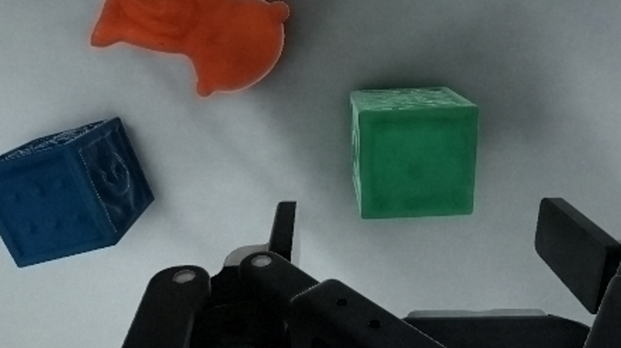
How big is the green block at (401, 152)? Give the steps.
Physical size ~ 6.5 cm
Endpoints: (352, 155), (475, 150)
Size in the image = sqrt((475 - 352)**2 + (155 - 150)**2) = 123 px
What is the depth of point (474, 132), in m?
0.20
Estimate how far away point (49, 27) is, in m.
0.24
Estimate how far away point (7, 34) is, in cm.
24.0
